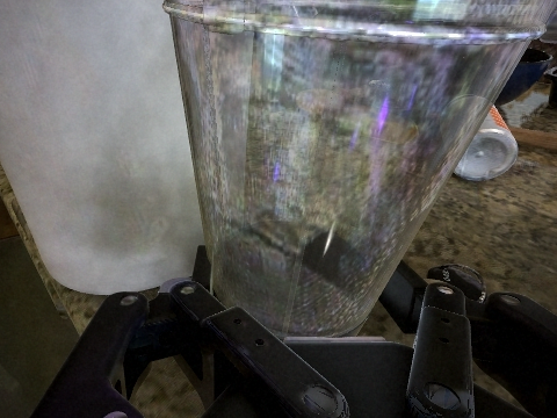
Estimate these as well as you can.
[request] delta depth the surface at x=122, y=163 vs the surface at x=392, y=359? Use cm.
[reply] 4.7
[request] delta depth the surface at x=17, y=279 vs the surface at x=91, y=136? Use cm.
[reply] 43.9
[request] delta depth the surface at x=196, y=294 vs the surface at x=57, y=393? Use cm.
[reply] 3.9
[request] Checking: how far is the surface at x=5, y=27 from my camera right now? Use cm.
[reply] 10.4
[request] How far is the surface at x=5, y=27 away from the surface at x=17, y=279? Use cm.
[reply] 63.4
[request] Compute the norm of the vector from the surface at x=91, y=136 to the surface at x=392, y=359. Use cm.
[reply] 13.0
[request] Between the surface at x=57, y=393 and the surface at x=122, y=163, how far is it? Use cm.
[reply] 9.4
